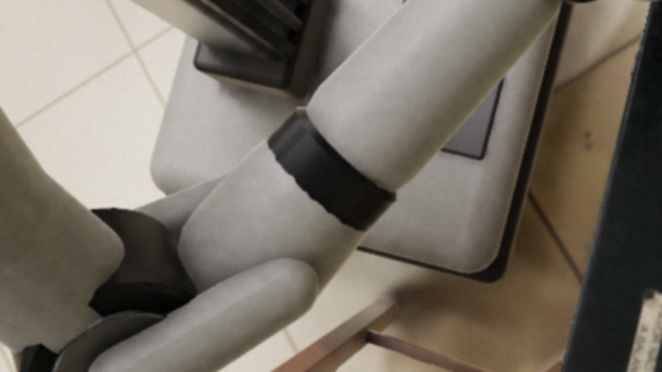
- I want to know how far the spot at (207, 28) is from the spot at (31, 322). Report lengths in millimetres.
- ~860 mm
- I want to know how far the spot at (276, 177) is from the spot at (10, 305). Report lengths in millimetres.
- ~124 mm
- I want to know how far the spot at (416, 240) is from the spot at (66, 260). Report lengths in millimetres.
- ~1015 mm
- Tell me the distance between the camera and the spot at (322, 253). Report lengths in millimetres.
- ~562 mm
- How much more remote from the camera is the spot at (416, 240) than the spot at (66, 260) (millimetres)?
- ~991 mm
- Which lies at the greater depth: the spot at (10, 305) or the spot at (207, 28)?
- the spot at (207, 28)
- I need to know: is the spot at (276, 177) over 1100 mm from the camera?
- no
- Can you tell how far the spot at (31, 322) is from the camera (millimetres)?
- ~525 mm
